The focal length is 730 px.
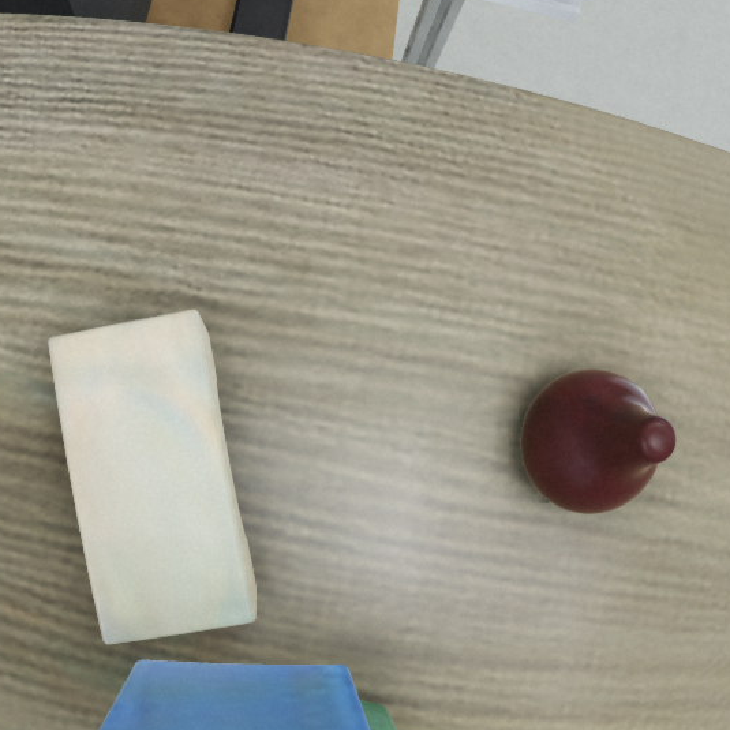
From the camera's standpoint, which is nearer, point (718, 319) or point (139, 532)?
point (139, 532)

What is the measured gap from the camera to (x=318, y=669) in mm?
87

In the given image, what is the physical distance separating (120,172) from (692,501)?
165mm

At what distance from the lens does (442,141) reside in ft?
0.571

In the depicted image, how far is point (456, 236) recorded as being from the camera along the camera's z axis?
0.563 feet

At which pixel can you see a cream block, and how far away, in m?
(133, 482), 0.127 m

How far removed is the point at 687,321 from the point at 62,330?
0.511 feet

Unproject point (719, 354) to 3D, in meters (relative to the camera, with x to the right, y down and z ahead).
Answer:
(0.095, -0.003, 0.179)

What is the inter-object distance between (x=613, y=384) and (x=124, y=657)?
124 millimetres

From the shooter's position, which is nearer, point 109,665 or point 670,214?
point 109,665

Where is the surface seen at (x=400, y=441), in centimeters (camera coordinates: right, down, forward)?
(0.8, 1.7, 16.4)

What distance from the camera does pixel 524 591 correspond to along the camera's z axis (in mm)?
165

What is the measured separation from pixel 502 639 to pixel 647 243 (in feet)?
0.345

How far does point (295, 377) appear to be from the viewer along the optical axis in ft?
0.533

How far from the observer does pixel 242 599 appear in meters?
0.127

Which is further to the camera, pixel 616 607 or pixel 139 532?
pixel 616 607

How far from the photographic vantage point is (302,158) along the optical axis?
0.168 m

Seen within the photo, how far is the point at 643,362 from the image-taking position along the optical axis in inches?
6.91
